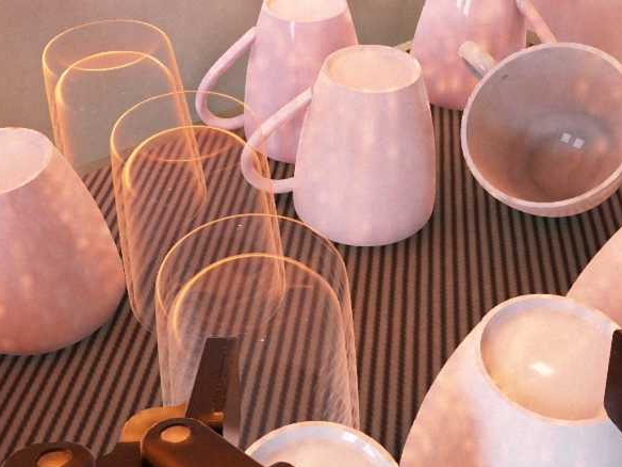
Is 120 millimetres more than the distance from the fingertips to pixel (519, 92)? No
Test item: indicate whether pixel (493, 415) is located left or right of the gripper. right
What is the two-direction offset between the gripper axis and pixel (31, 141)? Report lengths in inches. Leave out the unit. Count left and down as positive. [5.6, -1.1]
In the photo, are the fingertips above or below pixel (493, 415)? Above
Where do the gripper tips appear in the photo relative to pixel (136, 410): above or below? Above
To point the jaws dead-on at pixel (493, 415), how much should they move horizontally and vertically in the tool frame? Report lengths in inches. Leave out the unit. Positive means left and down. [-1.1, 1.2]
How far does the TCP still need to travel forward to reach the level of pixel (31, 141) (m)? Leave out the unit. 0.146
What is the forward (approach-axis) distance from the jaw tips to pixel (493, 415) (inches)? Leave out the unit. 0.7
